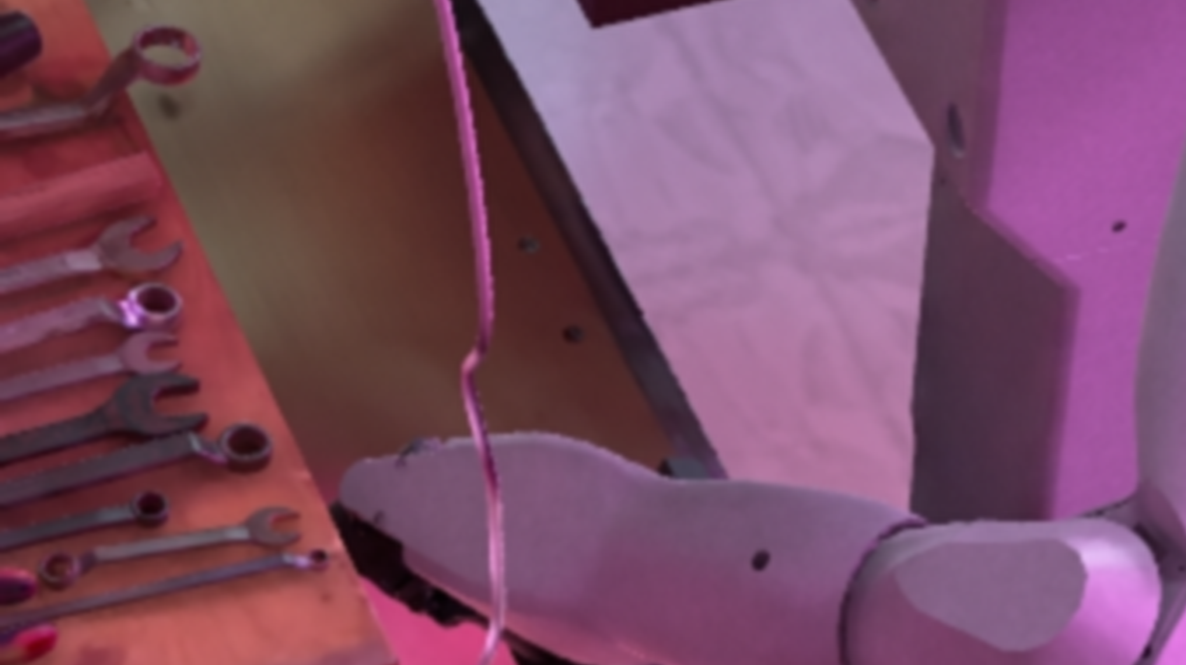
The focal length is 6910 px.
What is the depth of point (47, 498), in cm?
333.7
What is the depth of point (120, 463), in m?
3.35
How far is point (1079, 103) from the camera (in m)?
3.55
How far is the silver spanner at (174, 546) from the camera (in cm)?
335.2
